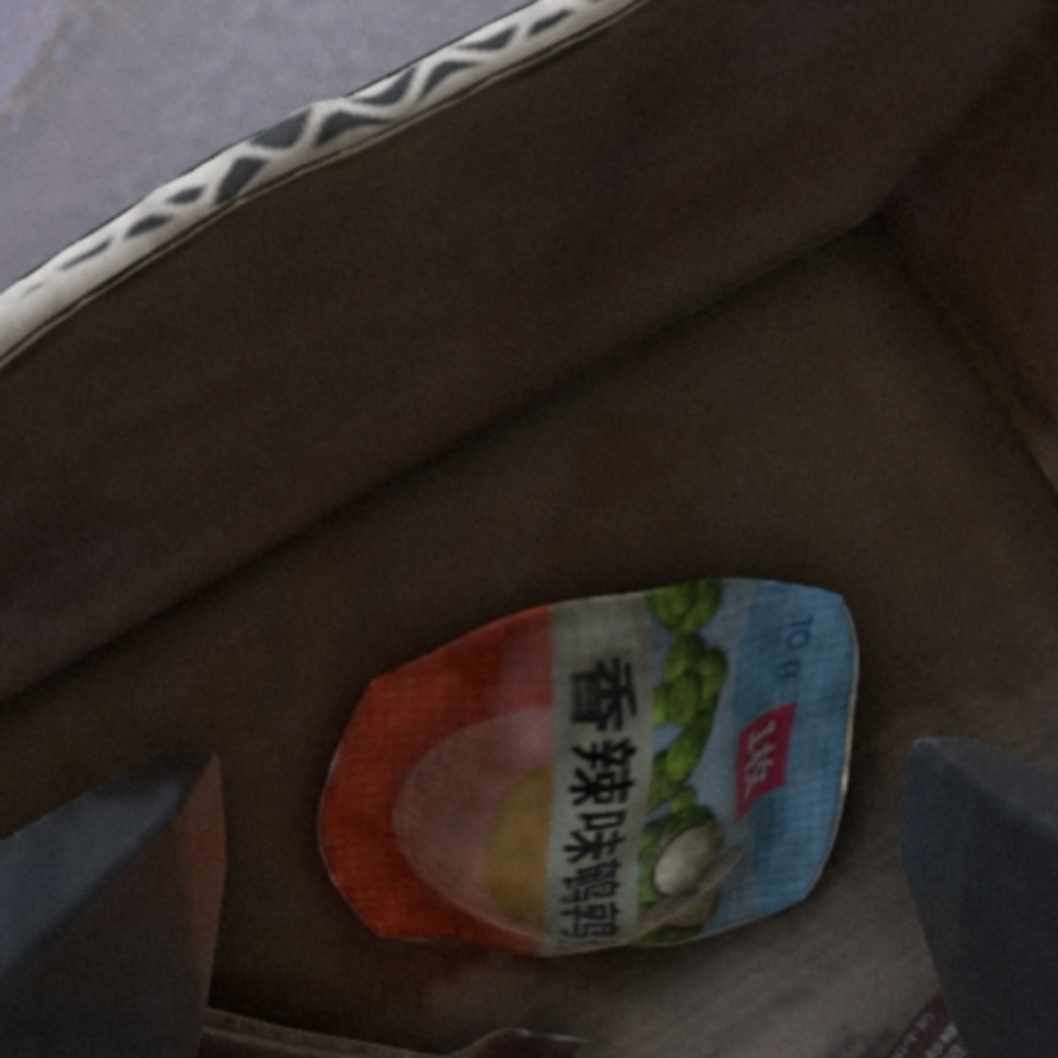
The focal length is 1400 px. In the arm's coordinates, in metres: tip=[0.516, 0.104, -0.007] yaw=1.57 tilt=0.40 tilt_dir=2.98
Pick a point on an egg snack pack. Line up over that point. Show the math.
Egg snack pack: pixel (539, 747)
Going straight down, the gripper lands at: (547, 797)
Gap right in the picture ≈ -0.001 m
Gap up in the picture ≈ 0.005 m
Picture right, in the arm's axes = (cos(yaw), sin(yaw)) = (cos(1.57), sin(1.57)) = (0.001, 1.000)
Picture up, in the arm's axes = (-sin(yaw), cos(yaw)) = (-1.000, 0.001)
Move = gap right * picture right + gap up * picture up = -0.001 * (0.001, 1.000) + 0.005 * (-1.000, 0.001) = (-0.005, -0.001) m
New position = tip + move = (0.516, 0.104) + (-0.005, -0.001) = (0.511, 0.103) m
Distance to move = sqrt((-0.005)^2 + (-0.001)^2) = 0.005 m
Lined up already (within 0.02 m)? 0.005 < 0.02, so yes
